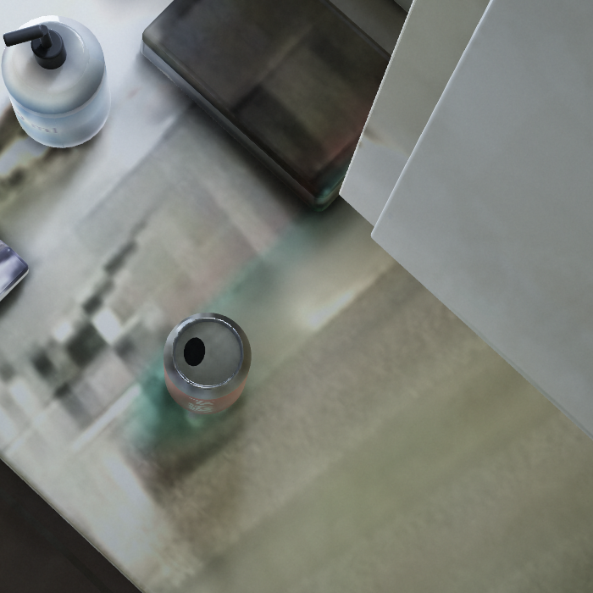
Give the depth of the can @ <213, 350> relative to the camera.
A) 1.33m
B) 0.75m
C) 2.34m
A
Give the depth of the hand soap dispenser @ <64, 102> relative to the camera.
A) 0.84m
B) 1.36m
B
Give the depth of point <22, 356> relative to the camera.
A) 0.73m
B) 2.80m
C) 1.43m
C
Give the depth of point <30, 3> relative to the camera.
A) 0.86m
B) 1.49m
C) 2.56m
B
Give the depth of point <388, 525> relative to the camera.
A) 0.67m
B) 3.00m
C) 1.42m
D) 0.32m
C
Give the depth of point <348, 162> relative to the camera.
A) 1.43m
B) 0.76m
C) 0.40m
A
